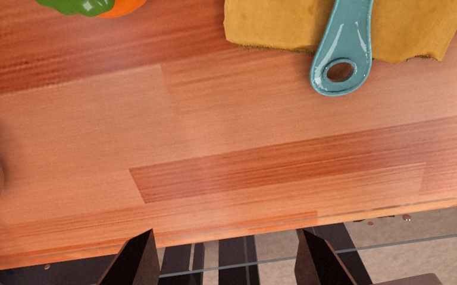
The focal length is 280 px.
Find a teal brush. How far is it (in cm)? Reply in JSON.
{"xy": [348, 16], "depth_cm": 12.4}
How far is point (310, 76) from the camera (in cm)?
14.1
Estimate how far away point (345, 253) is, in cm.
37.5
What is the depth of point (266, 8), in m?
0.127
